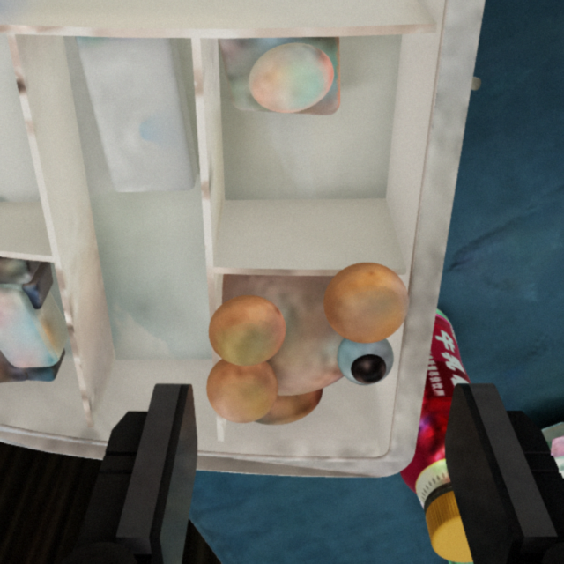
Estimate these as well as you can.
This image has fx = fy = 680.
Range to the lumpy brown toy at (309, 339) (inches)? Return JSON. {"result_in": 6.8}
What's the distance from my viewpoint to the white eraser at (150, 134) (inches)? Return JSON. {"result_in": 6.7}
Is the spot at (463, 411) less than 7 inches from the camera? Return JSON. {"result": true}
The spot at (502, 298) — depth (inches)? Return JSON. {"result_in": 18.1}
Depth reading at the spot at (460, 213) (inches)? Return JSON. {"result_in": 16.7}
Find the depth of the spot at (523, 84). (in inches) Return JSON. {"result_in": 15.0}
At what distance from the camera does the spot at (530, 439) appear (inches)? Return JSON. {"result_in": 4.9}
